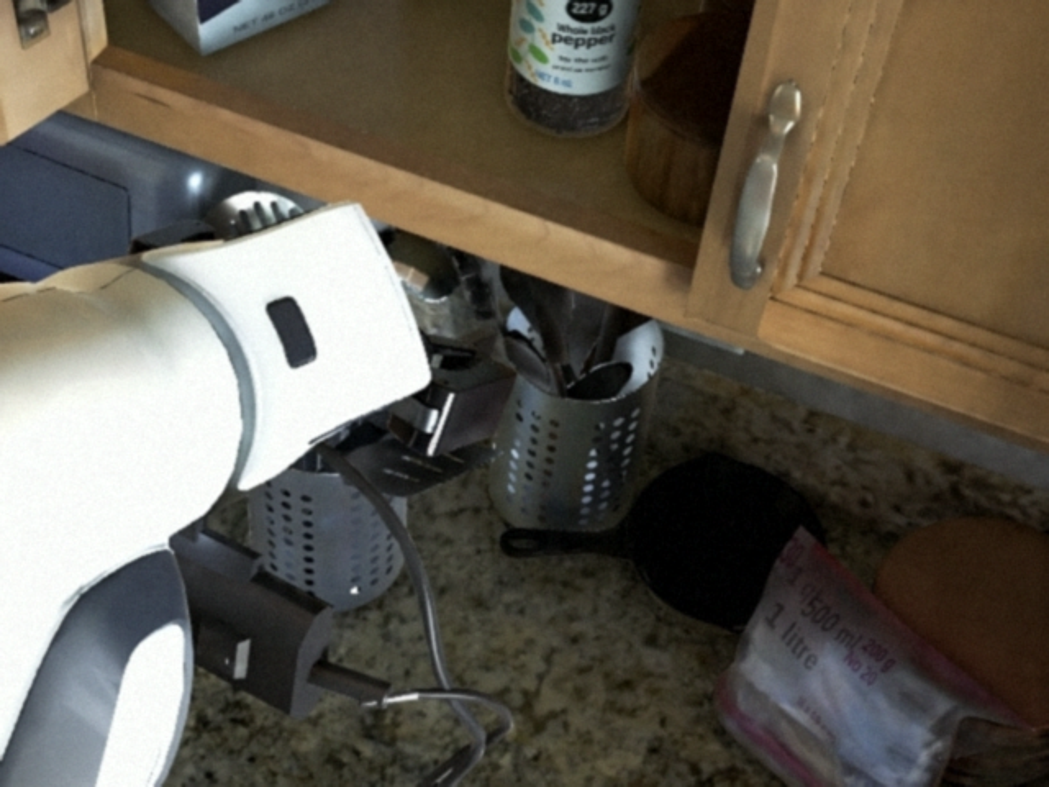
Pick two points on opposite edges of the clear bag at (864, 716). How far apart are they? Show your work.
Physical size ≈ 17.2 cm
Endpoints: (751, 618), (939, 782)
Size in the image = √((939 - 751)² + (782 - 618)²) = 249 px
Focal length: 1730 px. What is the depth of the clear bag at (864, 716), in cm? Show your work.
Distance from the camera = focal length × physical size / size in the image = 1730 × 17.2 / 249 = 119.5 cm
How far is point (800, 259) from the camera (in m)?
0.792
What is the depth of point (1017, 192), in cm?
72.7
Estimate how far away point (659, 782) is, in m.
1.246
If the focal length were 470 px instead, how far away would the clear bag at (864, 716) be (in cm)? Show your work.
Distance from the camera = focal length × physical size / size in the image = 470 × 17.2 / 249 = 32.5 cm
